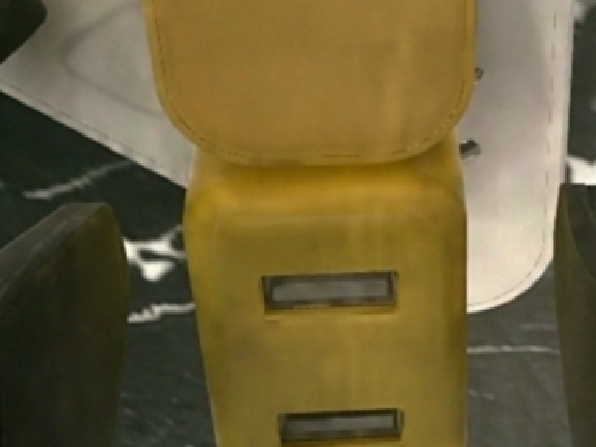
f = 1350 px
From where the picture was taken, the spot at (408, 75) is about 12 cm away.
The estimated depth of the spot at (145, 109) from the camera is 17 cm.
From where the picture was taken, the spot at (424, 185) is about 12 cm away.
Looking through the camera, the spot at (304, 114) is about 12 cm away.
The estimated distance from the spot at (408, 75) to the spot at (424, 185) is 1 cm.
